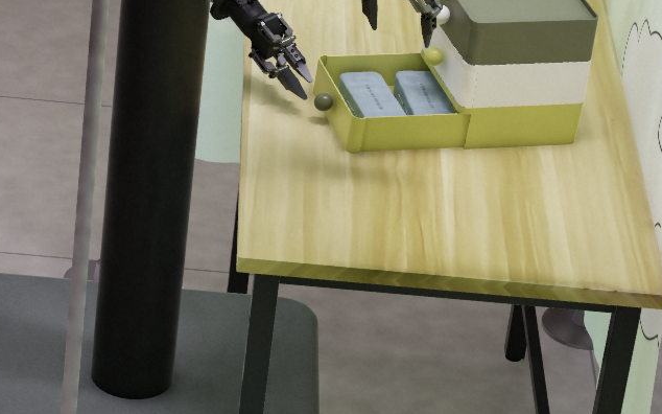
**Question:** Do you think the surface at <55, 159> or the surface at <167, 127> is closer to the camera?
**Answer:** The surface at <167, 127>.

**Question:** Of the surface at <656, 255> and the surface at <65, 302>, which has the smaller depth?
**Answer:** The surface at <656, 255>.

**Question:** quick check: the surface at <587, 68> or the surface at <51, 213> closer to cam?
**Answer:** The surface at <587, 68>.

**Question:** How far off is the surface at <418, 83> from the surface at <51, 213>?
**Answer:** Roughly 1.27 meters.

